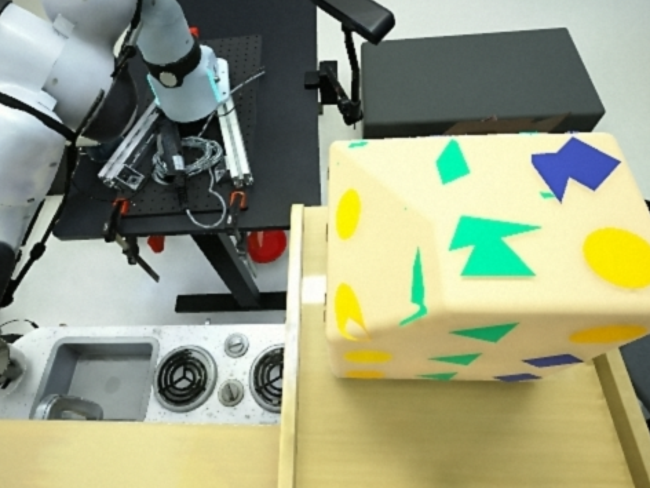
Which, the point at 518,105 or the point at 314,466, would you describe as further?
the point at 518,105

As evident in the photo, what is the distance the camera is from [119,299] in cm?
150.4

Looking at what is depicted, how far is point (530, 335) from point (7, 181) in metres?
0.527

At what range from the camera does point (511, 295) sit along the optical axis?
194mm

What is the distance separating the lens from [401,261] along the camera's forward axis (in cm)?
22.6

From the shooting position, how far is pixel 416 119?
1560 mm

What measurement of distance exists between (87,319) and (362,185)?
1.572 m

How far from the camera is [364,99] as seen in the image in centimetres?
163.9

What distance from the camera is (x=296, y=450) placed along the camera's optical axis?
12.77 inches

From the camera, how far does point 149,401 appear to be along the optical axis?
76.9 cm

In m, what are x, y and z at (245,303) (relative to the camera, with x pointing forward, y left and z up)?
(1.397, 0.292, -0.220)

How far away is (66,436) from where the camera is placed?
35.6 centimetres

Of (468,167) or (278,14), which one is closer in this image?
(468,167)

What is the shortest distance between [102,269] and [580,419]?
1698 mm

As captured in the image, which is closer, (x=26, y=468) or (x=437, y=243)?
(x=437, y=243)

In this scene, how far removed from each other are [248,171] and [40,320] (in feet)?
4.183

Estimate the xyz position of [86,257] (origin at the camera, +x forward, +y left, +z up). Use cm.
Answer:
(161.1, 103.6, -5.8)

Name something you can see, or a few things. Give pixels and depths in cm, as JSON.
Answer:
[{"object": "grey cable", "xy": [197, 166], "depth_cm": 84.1}, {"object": "colorful block", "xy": [512, 225], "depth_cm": 21.2}]
